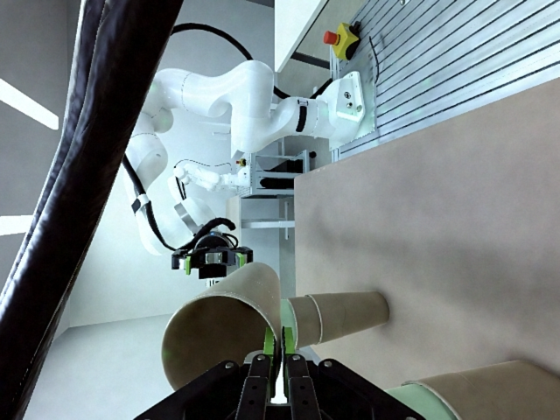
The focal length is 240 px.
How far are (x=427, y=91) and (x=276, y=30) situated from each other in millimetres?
982

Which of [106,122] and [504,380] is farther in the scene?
[504,380]

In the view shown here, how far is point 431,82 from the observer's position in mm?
534

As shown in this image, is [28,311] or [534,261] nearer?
[28,311]

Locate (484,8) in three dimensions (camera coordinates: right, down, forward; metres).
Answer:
(0.373, -0.369, 0.435)

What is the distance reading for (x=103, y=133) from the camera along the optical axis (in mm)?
62

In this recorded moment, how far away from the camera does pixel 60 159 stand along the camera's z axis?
6.6 cm

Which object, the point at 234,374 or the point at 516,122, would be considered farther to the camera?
the point at 516,122

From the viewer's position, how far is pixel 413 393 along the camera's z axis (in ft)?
0.71

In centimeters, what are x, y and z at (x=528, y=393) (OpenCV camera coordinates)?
(23.9, 17.6, 22.9)

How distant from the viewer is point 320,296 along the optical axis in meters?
0.46

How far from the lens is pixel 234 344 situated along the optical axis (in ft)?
0.82

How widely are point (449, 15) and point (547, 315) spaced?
574mm

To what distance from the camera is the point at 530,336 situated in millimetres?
274

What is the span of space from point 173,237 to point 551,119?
2.183ft

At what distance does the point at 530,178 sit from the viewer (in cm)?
27.3

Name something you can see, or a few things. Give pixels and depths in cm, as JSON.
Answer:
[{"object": "emergency stop button", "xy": [352, 38], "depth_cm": 74.7}, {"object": "brown cup", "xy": [374, 308], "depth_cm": 46.4}]

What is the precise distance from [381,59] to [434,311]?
66.2 cm
